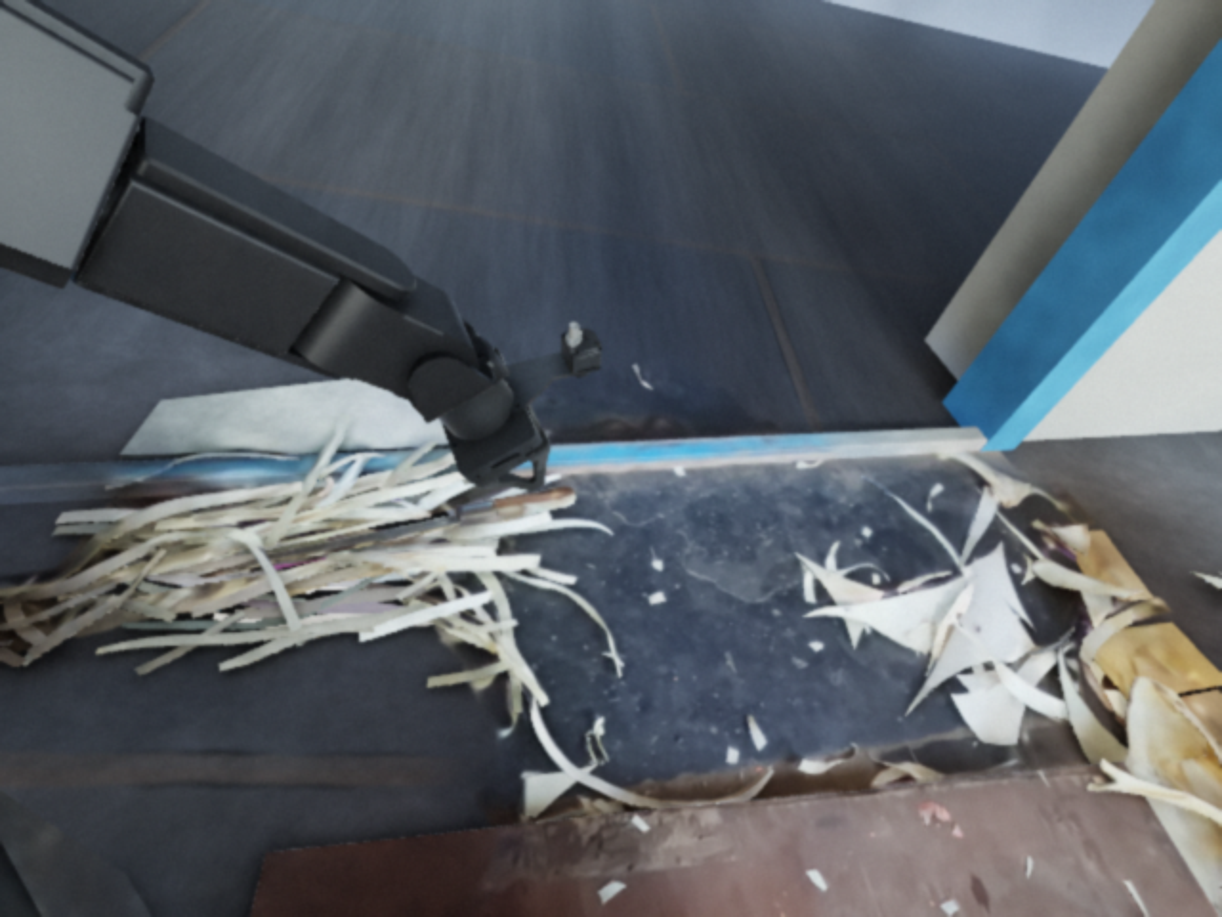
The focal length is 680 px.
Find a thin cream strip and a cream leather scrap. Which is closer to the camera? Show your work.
Thin cream strip: pixel (226, 532), depth ≈ 59.5 cm
Cream leather scrap: pixel (1171, 734), depth ≈ 65.9 cm
Comparison: 59.5 < 65.9
Closer to the camera: thin cream strip
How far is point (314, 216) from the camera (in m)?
0.374
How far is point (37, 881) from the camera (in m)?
0.255
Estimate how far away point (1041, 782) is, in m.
0.576
